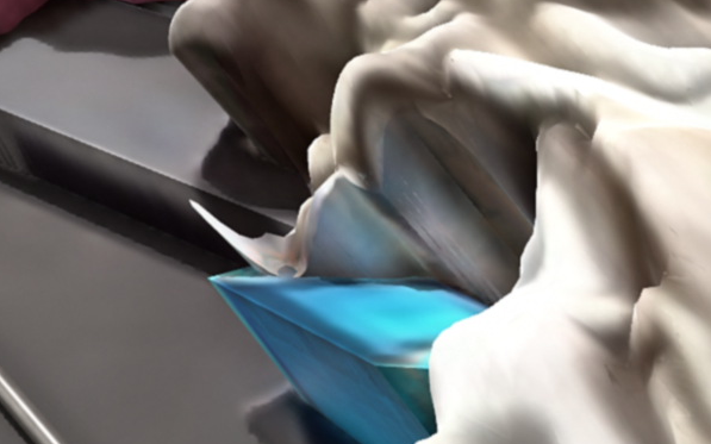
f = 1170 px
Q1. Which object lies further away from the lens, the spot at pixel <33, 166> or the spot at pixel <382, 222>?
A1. spot at pixel <33, 166>

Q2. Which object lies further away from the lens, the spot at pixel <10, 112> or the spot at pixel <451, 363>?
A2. spot at pixel <10, 112>

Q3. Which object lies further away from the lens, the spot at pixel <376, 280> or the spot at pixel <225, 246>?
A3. spot at pixel <225, 246>

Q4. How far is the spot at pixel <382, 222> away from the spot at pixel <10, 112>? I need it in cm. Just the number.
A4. 9.5

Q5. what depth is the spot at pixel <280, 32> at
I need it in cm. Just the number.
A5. 20.1

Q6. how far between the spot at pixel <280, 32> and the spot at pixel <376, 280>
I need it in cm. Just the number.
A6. 4.9

